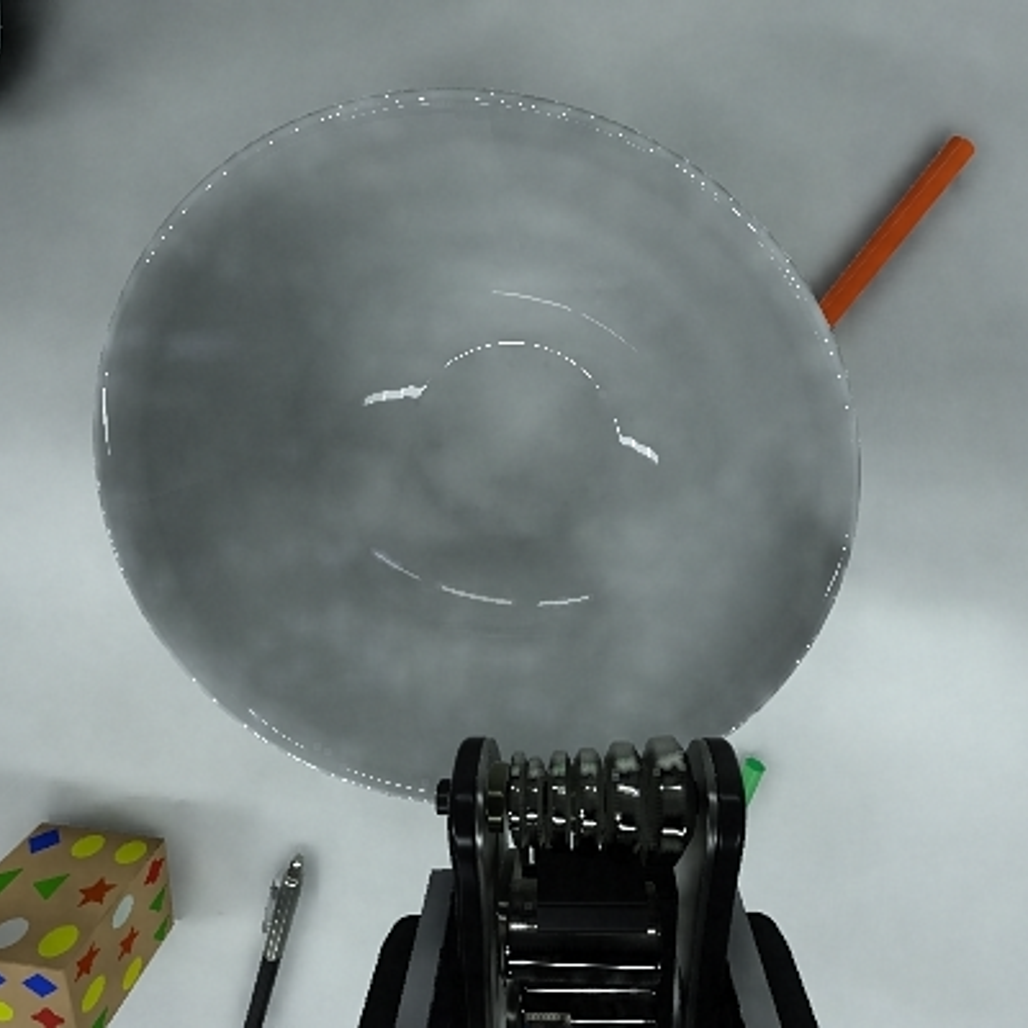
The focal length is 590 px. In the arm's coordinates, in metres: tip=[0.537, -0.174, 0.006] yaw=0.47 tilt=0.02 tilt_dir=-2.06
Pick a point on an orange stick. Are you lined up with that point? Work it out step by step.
Orange stick: pixel (923, 191)
Going straight down, the gripper lands at: (581, 710)
Error right in the image ≈ 0.096 m
Error up in the image ≈ 0.136 m
Image right, in the arm's axes = (cos(yaw), sin(yaw)) = (cos(0.47), sin(0.47)) = (0.892, 0.453)
Image up, in the arm's axes = (-sin(yaw), cos(yaw)) = (-0.453, 0.892)
Move = error right * image right + error up * image up = 0.096 * (0.892, 0.453) + 0.136 * (-0.453, 0.892) = (0.024, 0.165) m
New position = tip + move = (0.537, -0.174) + (0.024, 0.165) = (0.561, -0.009) m
Length of the move = sqrt(0.024^2 + 0.165^2) = 0.167 m
Lined up (within 0.02 m)? 0.167 >= 0.02, so no
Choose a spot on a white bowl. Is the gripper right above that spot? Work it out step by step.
White bowl: pixel (597, 466)
Going straight down, the gripper lands at: (581, 710)
Error right in the image ≈ 0.006 m
Error up in the image ≈ 0.058 m
Image right, in the arm's axes = (cos(yaw), sin(yaw)) = (cos(0.47), sin(0.47)) = (0.892, 0.453)
Image up, in the arm's axes = (-sin(yaw), cos(yaw)) = (-0.453, 0.892)
Move = error right * image right + error up * image up = 0.006 * (0.892, 0.453) + 0.058 * (-0.453, 0.892) = (-0.021, 0.054) m
New position = tip + move = (0.537, -0.174) + (-0.021, 0.054) = (0.516, -0.120) m
Length of the move = sqrt((-0.021)^2 + 0.054^2) = 0.058 m
Lined up (within 0.02 m)? 0.058 >= 0.02, so no
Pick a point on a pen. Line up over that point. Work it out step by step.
Pen: pixel (258, 1016)
Going straight down, the gripper lands at: (581, 710)
Error right in the image ≈ -0.151 m
Error up in the image ≈ -0.209 m
Image right, in the arm's axes = (cos(yaw), sin(yaw)) = (cos(0.47), sin(0.47)) = (0.892, 0.453)
Image up, in the arm's axes = (-sin(yaw), cos(yaw)) = (-0.453, 0.892)
Move = error right * image right + error up * image up = -0.151 * (0.892, 0.453) + (-0.209) * (-0.453, 0.892) = (-0.040, -0.255) m
New position = tip + move = (0.537, -0.174) + (-0.040, -0.255) = (0.497, -0.429) m
Length of the move = sqrt((-0.040)^2 + (-0.255)^2) = 0.258 m
Lined up before the move (within 0.02 m)? 0.258 >= 0.02, so no
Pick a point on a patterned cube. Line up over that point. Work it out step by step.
Patterned cube: pixel (44, 967)
Going straight down, the gripper lands at: (581, 710)
Error right in the image ≈ -0.186 m
Error up in the image ≈ -0.110 m
Image right, in the arm's axes = (cos(yaw), sin(yaw)) = (cos(0.47), sin(0.47)) = (0.892, 0.453)
Image up, in the arm's axes = (-sin(yaw), cos(yaw)) = (-0.453, 0.892)
Move = error right * image right + error up * image up = -0.186 * (0.892, 0.453) + (-0.110) * (-0.453, 0.892) = (-0.116, -0.182) m
New position = tip + move = (0.537, -0.174) + (-0.116, -0.182) = (0.421, -0.356) m
Length of the move = sqrt((-0.116)^2 + (-0.182)^2) = 0.216 m
Lined up before the move (within 0.02 m)? 0.216 >= 0.02, so no
